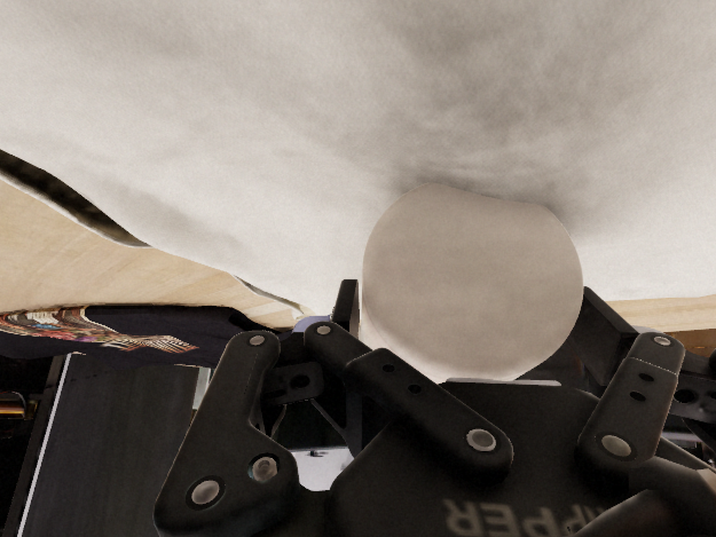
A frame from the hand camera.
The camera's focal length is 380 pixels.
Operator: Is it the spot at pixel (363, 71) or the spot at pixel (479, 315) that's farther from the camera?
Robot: the spot at pixel (479, 315)
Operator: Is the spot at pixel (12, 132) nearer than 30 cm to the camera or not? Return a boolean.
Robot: true
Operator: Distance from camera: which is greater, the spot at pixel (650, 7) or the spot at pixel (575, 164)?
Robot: the spot at pixel (575, 164)
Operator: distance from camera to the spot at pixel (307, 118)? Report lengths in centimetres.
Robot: roughly 12.4 cm
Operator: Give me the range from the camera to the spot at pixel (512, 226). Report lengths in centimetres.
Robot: roughly 14.1 cm
